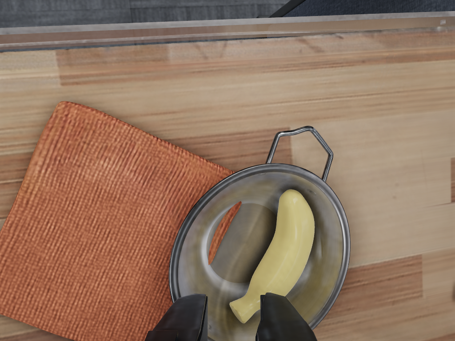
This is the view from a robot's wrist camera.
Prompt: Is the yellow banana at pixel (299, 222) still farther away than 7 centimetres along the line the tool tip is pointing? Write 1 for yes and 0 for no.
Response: 0

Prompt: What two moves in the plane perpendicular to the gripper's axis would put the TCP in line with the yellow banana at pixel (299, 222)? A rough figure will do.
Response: right: 3 centimetres / up: 3 centimetres

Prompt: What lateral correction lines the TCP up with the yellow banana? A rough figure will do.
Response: right: 3 centimetres

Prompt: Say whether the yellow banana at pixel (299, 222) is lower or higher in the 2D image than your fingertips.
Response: higher

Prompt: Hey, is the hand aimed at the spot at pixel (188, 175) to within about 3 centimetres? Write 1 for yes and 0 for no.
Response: 0

